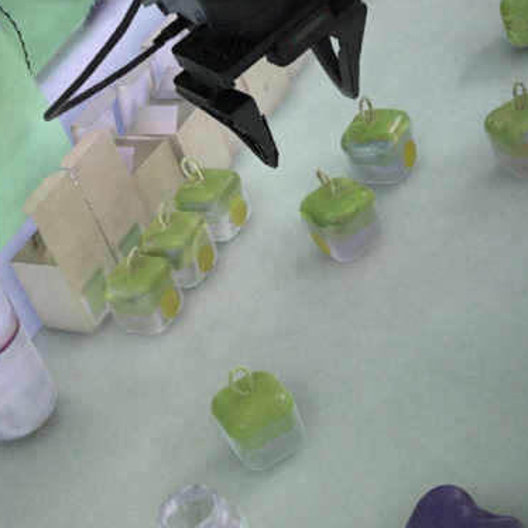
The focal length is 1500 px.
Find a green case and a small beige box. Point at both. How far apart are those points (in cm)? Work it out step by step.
Green case: at (508, 129), depth: about 103.5 cm
Small beige box: at (64, 298), depth: about 110.1 cm
Difference in the image plane: about 33.0 cm
Depth difference = 110.1 - 103.5 = 6.6 cm
Total distance = sqrt(difference in the image plane^2 + depth difference^2) = sqrt(33.0^2 + 6.6^2) = 33.7 cm
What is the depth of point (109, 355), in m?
1.08
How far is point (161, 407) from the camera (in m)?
1.01
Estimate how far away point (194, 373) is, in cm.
102.9
